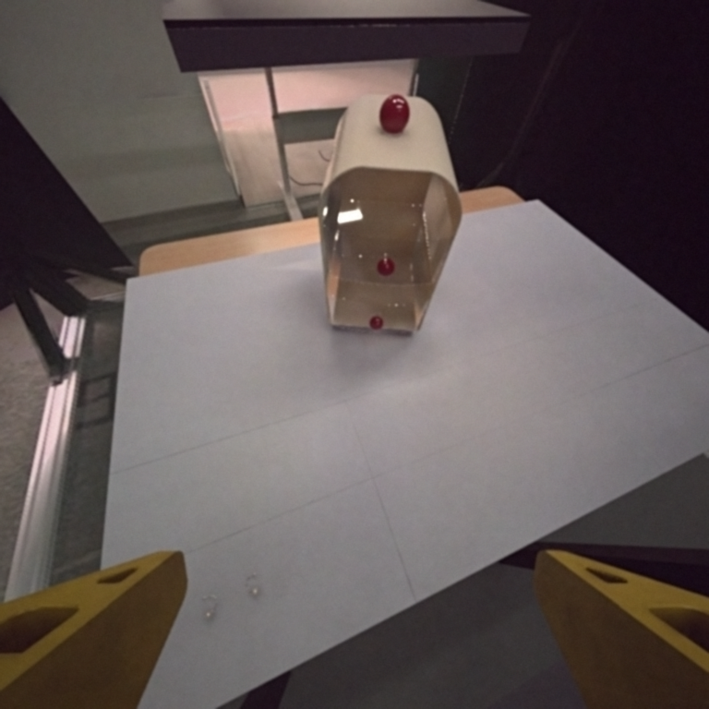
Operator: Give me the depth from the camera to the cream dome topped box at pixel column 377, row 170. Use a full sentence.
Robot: The cream dome topped box at pixel column 377, row 170 appears at a camera distance of 33.8 cm.
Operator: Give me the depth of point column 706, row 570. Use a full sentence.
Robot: Point column 706, row 570 appears at a camera distance of 31.8 cm.
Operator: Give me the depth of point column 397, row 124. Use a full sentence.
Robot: Point column 397, row 124 appears at a camera distance of 22.4 cm.
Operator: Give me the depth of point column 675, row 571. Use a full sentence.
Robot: Point column 675, row 571 appears at a camera distance of 34.9 cm.
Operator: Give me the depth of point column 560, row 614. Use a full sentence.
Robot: Point column 560, row 614 appears at a camera distance of 6.6 cm.
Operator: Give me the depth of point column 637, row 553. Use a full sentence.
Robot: Point column 637, row 553 appears at a camera distance of 40.6 cm.
